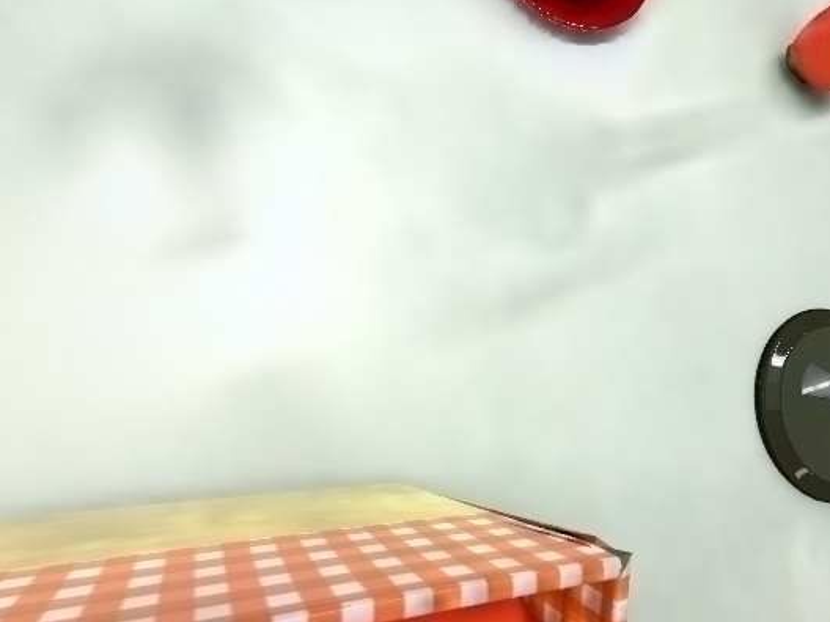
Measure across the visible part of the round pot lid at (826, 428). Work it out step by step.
Physical span ≈ 11.0 cm
Edges: (826, 309), (826, 502)
Apparent span = 502 − 309 = 193 px
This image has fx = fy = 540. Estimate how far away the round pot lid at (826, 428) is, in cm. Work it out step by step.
Distance = focal length × physical span / apparent span = 540 × 11.0 / 193 = 30.8 cm
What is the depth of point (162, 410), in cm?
19.9
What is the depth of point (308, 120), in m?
0.231
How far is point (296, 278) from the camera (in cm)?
22.1
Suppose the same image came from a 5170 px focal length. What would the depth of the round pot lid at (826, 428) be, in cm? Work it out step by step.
Distance = focal length × physical span / apparent span = 5170 × 11.0 / 193 = 294.7 cm
